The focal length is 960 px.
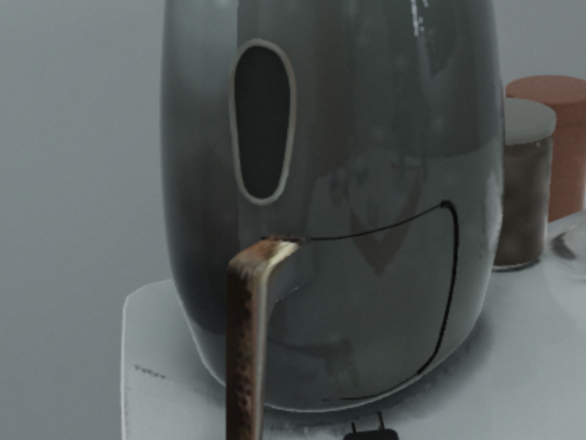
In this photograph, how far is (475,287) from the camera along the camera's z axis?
0.641 metres

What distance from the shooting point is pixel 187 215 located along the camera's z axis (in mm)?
573

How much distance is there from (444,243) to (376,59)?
0.129m

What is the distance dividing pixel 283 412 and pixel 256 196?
17.4 cm

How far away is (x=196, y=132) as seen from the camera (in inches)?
21.58

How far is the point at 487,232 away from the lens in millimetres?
629

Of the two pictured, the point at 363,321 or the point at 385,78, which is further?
the point at 363,321

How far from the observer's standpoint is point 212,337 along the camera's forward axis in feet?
1.985

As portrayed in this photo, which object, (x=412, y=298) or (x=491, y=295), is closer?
(x=412, y=298)

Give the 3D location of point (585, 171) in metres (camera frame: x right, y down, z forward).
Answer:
(0.255, -0.043, 0.835)

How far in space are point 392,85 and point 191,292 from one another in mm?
179

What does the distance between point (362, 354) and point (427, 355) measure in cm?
6.1

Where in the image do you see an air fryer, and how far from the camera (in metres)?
[335, 113], 0.522 metres

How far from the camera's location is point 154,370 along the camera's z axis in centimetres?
69.0

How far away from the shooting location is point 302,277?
0.541 m

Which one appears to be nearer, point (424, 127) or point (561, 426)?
point (424, 127)

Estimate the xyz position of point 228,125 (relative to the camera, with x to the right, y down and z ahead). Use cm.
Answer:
(-3.5, -5.2, 53.2)

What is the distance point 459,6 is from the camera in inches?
21.90
